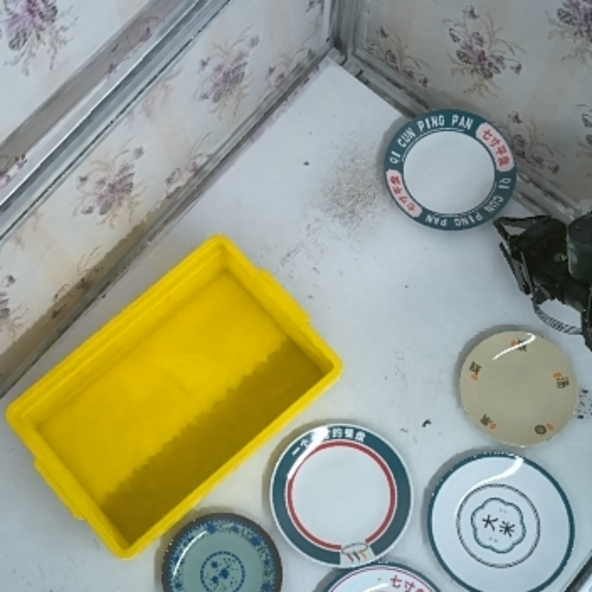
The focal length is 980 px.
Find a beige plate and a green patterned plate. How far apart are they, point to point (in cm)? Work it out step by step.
Beige plate: at (518, 396), depth ≈ 128.3 cm
Green patterned plate: at (207, 584), depth ≈ 124.3 cm
Difference across the image ≈ 47.1 cm
Depth difference = 128.3 − 124.3 = 4.0 cm
Distance = √(difference across the image² + depth difference²) = √(47.1² + 4.0²) = 47.3 cm
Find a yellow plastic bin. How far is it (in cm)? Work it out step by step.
Location: (185, 337)
Edge pixels: (57, 494), (287, 293)
Apparent size = √((287 − 57)² + (494 − 293)²) = 305 px
Actual size ≈ 37.8 cm
Distance from the camera = focal length × actual size ÷ apparent size = 980 × 37.8 ÷ 305 = 121.5 cm
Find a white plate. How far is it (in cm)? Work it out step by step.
Location: (466, 150)
Edge pixels: (383, 169), (516, 169)
Apparent size = 516 − 383 = 133 px
Actual size ≈ 18.3 cm
Distance from the camera = focal length × actual size ÷ apparent size = 980 × 18.3 ÷ 133 = 134.8 cm
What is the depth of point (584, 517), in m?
1.244
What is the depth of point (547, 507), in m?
1.240
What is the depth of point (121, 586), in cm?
125.3
